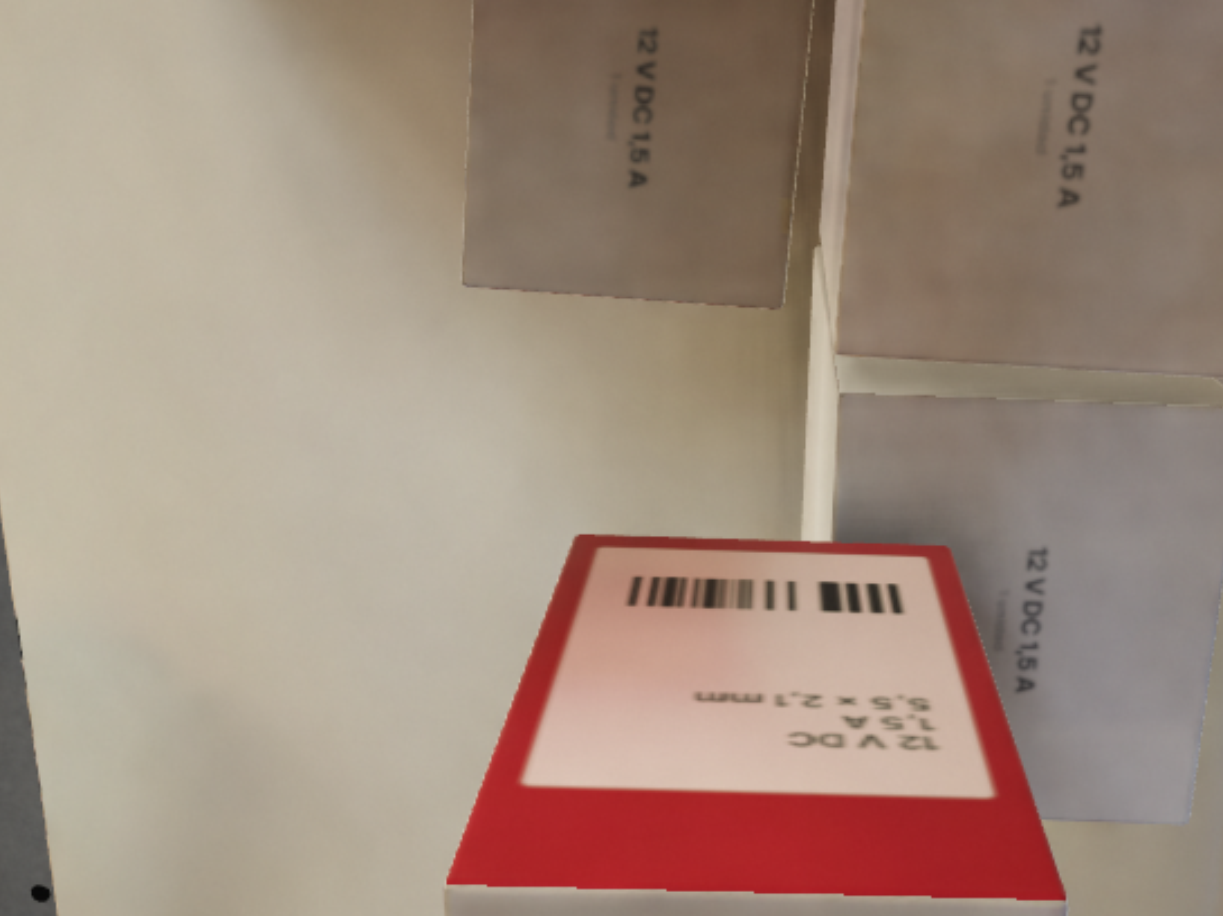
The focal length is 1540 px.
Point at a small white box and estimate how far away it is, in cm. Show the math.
Location: (586, 95)
Opposite edges: (469, 87), (803, 113)
Span in pixels = sqrt((803 - 469)^2 + (113 - 87)^2) = 335 px
Actual span: about 5.5 cm
Depth = focal length * actual span / span in pixels = 1540 * 5.5 / 335 = 25.3 cm
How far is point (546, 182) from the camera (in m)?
0.256
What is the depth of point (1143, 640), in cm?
25.0
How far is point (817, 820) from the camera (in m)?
0.151
